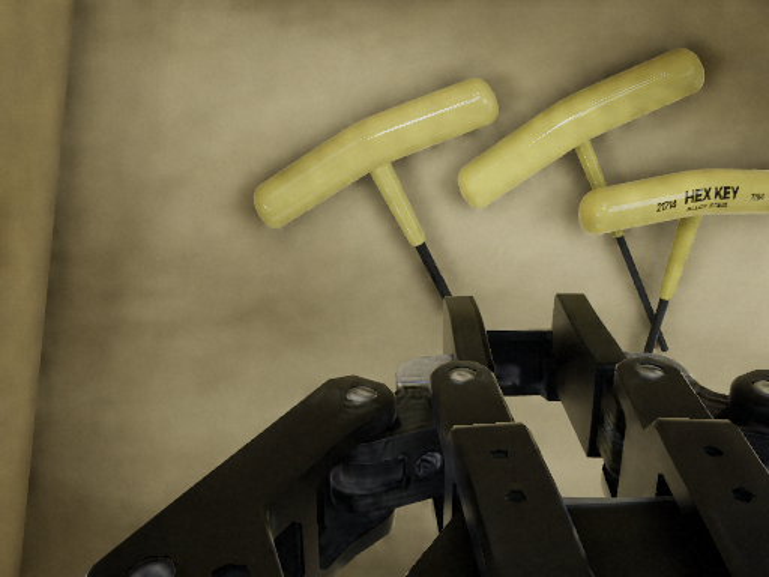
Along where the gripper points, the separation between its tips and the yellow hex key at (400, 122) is 2.1 inches.
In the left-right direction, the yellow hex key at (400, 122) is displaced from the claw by 1.0 inches to the left.
